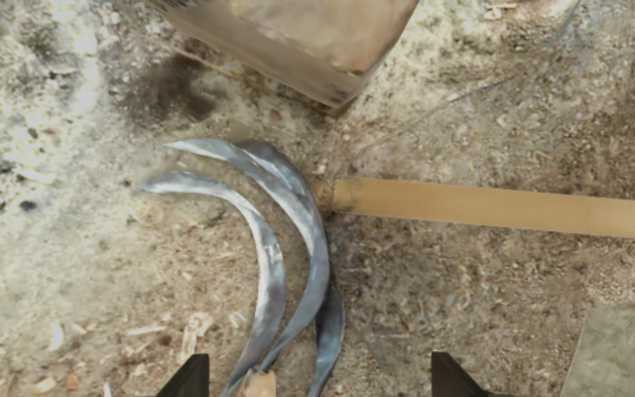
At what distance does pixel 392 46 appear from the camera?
0.648 feet

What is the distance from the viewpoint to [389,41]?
19.4cm

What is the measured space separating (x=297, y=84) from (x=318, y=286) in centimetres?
21.2

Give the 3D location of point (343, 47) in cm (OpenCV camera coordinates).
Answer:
(1.5, -8.8, 19.1)

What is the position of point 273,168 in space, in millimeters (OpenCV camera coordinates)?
(-48, -33, 362)

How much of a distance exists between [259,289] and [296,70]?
0.759ft

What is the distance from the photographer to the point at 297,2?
18.3 cm

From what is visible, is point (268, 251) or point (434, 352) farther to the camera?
point (268, 251)

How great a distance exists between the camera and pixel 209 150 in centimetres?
34.7

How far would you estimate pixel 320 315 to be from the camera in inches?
14.51

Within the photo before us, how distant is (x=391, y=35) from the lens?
192mm

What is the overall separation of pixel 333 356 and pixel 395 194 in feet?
0.64

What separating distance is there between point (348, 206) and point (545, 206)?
0.638ft

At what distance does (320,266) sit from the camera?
36.5cm

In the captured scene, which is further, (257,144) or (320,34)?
(257,144)

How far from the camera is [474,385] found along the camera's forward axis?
101mm
